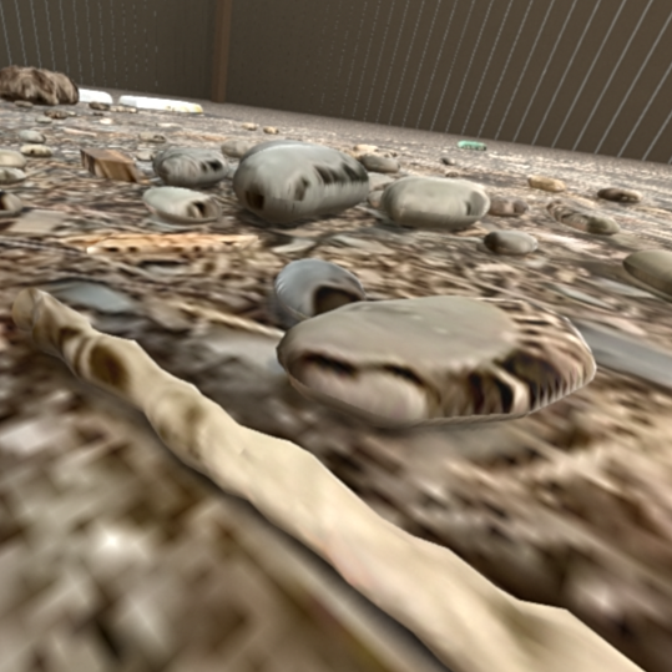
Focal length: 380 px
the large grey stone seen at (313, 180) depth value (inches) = 8.9
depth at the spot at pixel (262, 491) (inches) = 2.4
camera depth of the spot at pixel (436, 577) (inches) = 2.2
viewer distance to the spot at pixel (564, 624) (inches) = 2.3
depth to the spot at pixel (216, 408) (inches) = 2.7
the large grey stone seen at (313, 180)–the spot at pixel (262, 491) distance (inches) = 7.9
